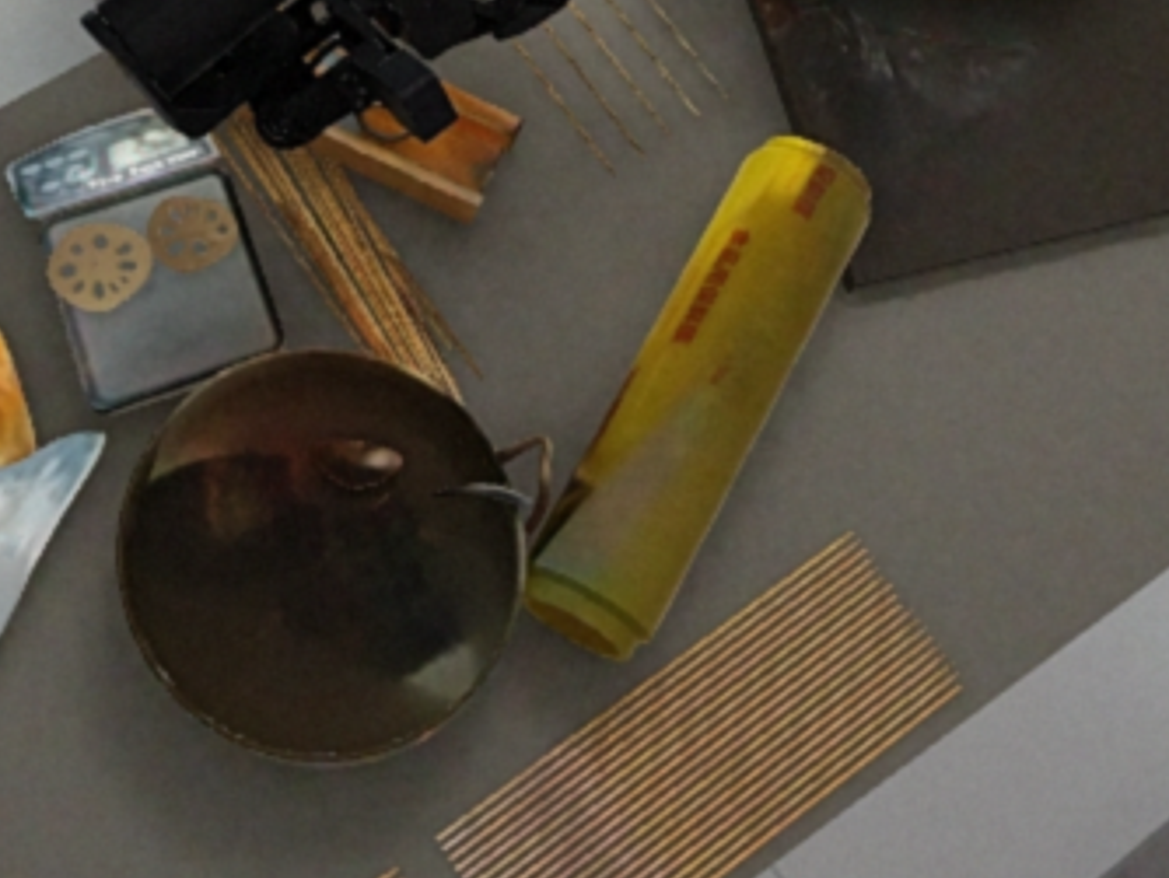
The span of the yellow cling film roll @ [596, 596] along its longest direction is 0.42 meters.
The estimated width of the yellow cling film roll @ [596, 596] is 0.10 meters.
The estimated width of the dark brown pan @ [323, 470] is 0.30 meters.
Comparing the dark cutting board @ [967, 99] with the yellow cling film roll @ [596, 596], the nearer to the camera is the yellow cling film roll.
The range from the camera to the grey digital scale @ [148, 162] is 1.50 meters.
